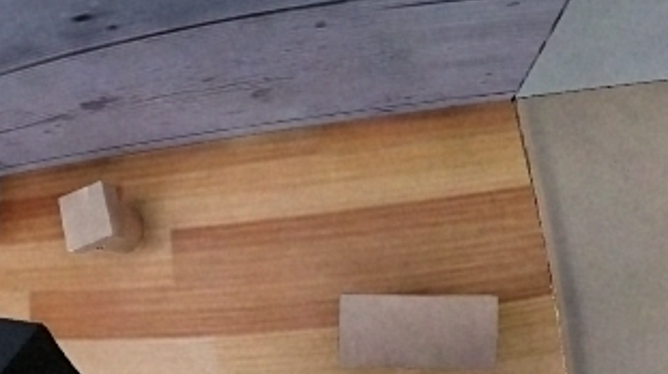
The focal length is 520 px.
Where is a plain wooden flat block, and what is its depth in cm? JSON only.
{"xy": [424, 334], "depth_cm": 18.3}
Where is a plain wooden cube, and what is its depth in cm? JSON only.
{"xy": [95, 220], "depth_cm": 22.5}
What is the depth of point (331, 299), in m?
0.254
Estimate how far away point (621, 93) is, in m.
0.276
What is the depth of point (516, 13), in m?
0.184
